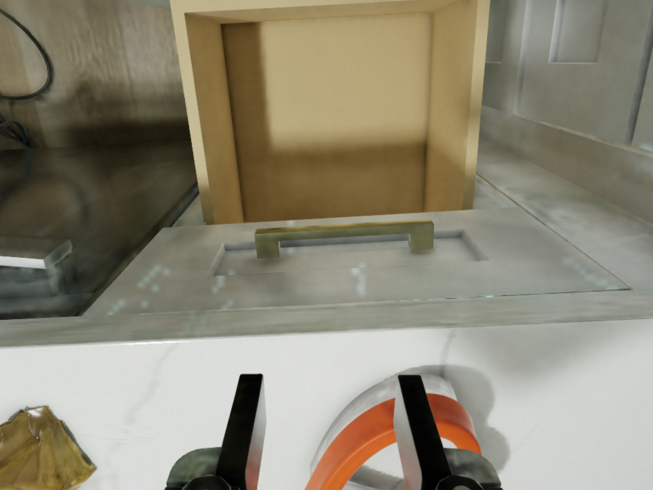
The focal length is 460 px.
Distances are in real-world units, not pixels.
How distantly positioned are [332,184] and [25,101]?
0.826 meters

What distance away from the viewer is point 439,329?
0.812 ft

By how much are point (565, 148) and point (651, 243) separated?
0.774ft

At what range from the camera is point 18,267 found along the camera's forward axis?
33.2cm

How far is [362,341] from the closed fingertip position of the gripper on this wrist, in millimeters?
102

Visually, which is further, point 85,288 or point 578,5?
point 578,5

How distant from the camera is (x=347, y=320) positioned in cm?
25.6

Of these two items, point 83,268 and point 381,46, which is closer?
point 83,268

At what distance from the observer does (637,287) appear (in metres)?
0.345

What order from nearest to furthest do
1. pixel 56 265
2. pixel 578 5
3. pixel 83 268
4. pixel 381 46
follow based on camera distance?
1. pixel 56 265
2. pixel 83 268
3. pixel 578 5
4. pixel 381 46

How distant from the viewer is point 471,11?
1.538 feet

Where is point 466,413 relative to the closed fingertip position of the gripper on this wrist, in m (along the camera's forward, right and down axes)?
(0.089, 0.071, 0.038)

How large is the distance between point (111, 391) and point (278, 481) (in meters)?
0.116

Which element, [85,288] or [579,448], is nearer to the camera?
[579,448]

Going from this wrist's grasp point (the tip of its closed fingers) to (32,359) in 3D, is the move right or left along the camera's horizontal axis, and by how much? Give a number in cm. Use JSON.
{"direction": "left", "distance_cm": 16.1}

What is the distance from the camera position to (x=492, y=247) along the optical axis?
381mm

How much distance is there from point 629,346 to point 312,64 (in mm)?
527

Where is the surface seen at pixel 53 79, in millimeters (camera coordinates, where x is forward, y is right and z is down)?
(1044, -622, -377)

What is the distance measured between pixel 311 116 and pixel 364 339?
1.587 ft

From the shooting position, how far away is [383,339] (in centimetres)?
24.9

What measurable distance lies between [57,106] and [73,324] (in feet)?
3.299

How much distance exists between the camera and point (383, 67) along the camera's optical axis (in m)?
0.645

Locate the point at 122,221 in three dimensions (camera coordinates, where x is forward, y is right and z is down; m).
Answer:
(0.503, -0.223, -0.026)

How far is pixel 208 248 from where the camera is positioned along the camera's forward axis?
413 millimetres

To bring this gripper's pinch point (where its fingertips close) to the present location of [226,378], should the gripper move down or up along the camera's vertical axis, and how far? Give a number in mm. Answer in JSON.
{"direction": "down", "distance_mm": 26}

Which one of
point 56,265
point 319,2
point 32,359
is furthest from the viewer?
point 319,2

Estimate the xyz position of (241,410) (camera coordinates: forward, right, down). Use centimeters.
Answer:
(12.7, -2.4, 4.6)
